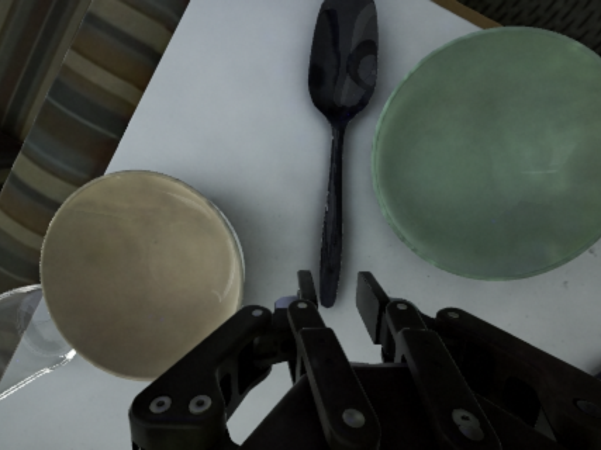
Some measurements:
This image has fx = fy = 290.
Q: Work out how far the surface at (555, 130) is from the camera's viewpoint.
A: 213 millimetres, roughly.
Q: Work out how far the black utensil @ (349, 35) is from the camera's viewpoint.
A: 230 millimetres, roughly.
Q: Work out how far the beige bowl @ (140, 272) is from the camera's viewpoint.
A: 266 millimetres, roughly.
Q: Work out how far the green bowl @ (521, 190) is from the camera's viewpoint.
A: 234 millimetres, roughly.
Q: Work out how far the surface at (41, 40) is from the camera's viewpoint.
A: 502 millimetres, roughly.
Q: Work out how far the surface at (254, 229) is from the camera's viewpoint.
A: 266 millimetres, roughly.
